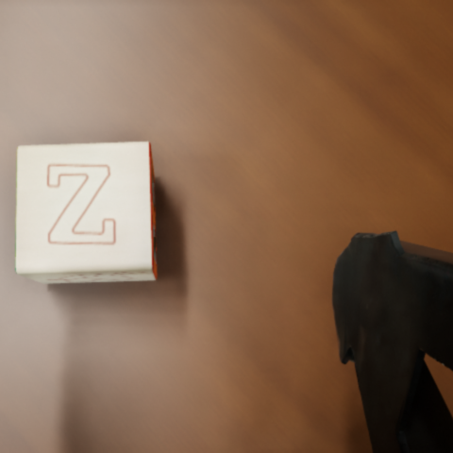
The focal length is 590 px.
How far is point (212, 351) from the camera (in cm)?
15.5
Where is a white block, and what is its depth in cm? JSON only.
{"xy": [83, 215], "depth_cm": 13.1}
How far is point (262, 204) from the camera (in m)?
0.161
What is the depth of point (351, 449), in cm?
15.0
